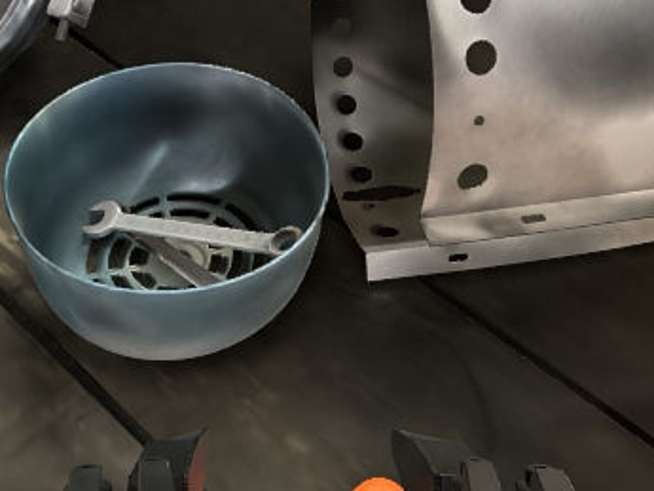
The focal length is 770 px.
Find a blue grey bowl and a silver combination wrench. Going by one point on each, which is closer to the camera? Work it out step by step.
Blue grey bowl: pixel (177, 131), depth ≈ 40.4 cm
Silver combination wrench: pixel (167, 226), depth ≈ 36.4 cm
Compare the depths: 36.4 < 40.4
Answer: silver combination wrench
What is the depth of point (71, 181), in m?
0.388
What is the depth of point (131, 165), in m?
0.408
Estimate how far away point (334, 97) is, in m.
0.436
